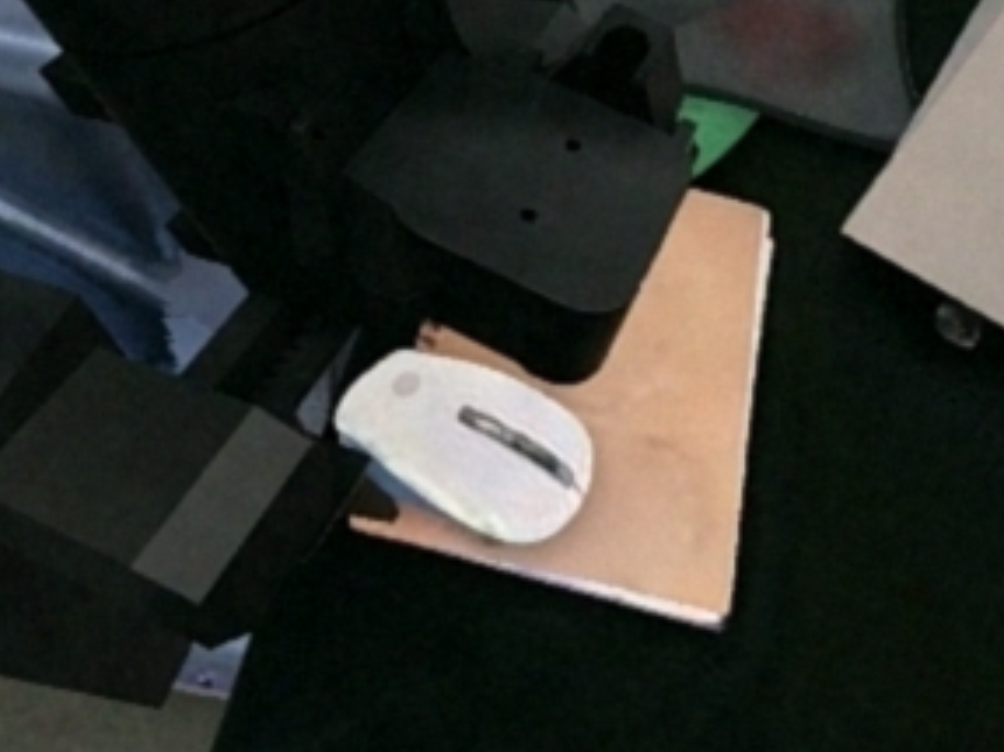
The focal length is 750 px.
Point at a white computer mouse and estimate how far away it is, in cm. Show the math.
Location: (428, 431)
Endpoints: (343, 395), (587, 490)
Apparent size = √((587 - 343)² + (490 - 395)²) = 262 px
Actual size ≈ 9.7 cm
Distance = focal length × actual size / apparent size = 750 × 9.7 / 262 = 27.8 cm
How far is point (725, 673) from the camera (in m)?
0.28
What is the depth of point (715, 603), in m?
0.28
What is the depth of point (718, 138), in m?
0.40
